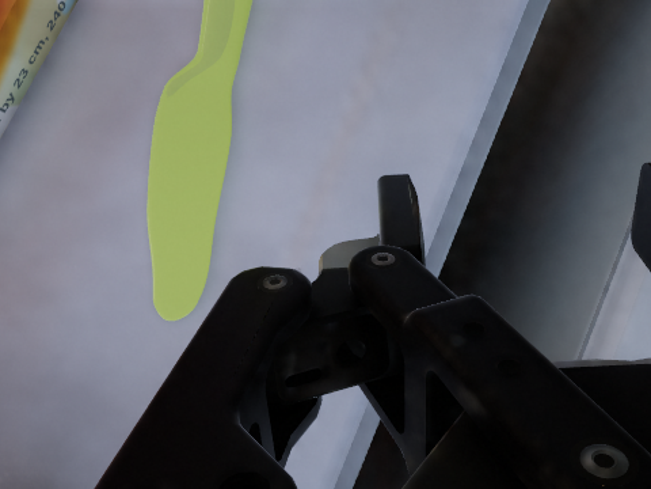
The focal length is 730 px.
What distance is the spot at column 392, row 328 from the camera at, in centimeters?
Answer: 11.1
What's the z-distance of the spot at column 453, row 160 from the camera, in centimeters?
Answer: 23.6
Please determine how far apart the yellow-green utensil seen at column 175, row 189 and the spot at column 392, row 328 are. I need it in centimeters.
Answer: 14.3
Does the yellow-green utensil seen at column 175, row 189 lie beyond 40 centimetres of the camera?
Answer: no
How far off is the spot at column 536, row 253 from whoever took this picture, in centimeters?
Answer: 37.2
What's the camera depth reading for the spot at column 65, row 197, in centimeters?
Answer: 24.1
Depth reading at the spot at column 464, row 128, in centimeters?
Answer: 23.6
